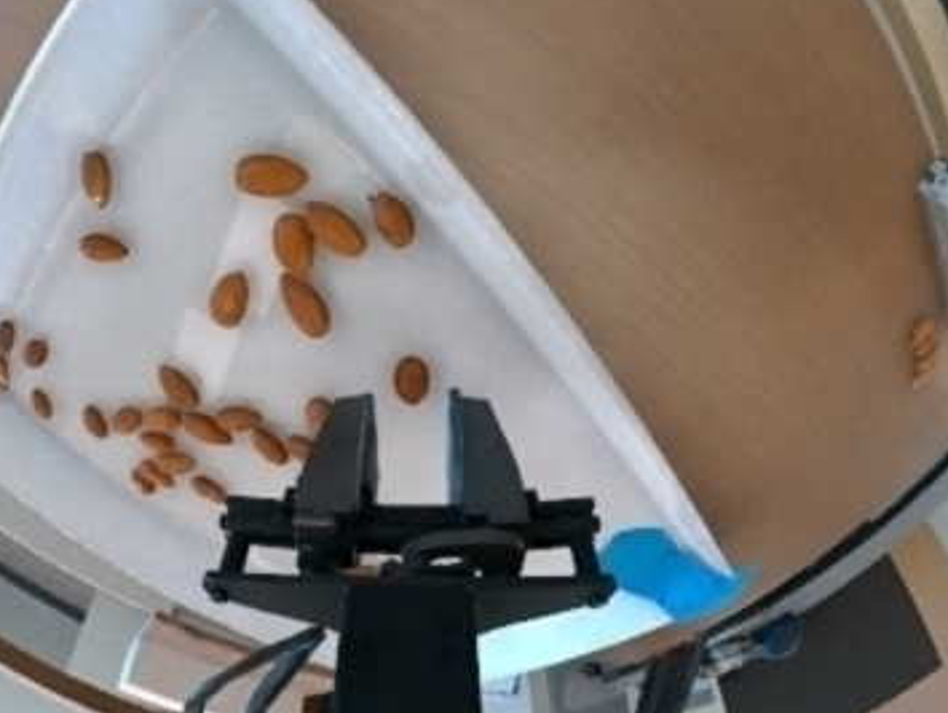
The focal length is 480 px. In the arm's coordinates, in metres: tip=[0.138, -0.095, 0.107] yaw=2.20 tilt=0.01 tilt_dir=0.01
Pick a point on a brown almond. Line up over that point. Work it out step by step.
Brown almond: at (413, 392)
Where the gripper would land: (412, 395)
Error right in the picture ≈ 0.000 m
Error up in the picture ≈ 0.001 m
Picture right, in the arm's axes = (cos(yaw), sin(yaw)) = (cos(2.20), sin(2.20)) = (-0.589, 0.808)
Picture up, in the arm's axes = (-sin(yaw), cos(yaw)) = (-0.808, -0.589)
Move = error right × picture right + error up × picture up = 0.000 × (-0.589, 0.808) + 0.001 × (-0.808, -0.589) = (-0.001, -0.001) m
New position = tip + move = (0.138, -0.095) + (-0.001, -0.001) = (0.137, -0.096) m
Distance to move = √((-0.001)² + (-0.001)²) = 0.001 m
Lined up before the move (within 0.02 m)? 0.001 < 0.02, so yes
